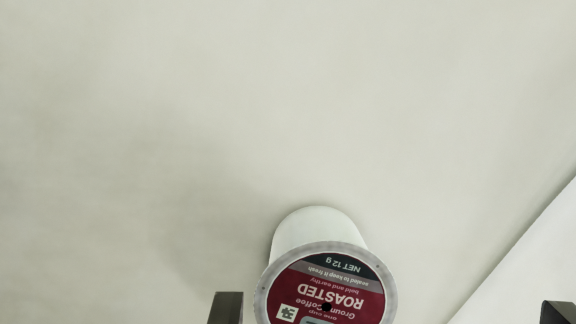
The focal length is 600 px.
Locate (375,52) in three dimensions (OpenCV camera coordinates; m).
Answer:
(0.033, -0.041, 0.225)

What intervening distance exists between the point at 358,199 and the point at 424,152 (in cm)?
3.3

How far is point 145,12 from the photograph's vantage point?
0.711ft

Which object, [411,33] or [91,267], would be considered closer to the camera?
[411,33]

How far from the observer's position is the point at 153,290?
10.17 inches

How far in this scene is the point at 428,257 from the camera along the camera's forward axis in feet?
0.845

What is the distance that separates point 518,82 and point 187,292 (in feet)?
0.523

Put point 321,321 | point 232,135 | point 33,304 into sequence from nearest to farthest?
1. point 321,321
2. point 232,135
3. point 33,304

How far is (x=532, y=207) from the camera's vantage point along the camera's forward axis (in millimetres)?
251

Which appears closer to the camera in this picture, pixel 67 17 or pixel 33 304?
pixel 67 17

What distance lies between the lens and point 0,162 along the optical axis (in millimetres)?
235

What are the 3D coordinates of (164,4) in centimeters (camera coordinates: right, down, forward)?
(-4.4, -5.6, 21.6)

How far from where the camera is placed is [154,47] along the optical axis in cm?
22.1

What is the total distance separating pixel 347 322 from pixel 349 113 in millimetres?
78

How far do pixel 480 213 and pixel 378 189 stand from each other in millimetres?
45

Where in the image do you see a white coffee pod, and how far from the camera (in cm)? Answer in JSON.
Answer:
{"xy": [341, 308], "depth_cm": 21.1}

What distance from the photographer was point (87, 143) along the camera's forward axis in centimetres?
23.4

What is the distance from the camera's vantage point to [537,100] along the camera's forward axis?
23.4 cm
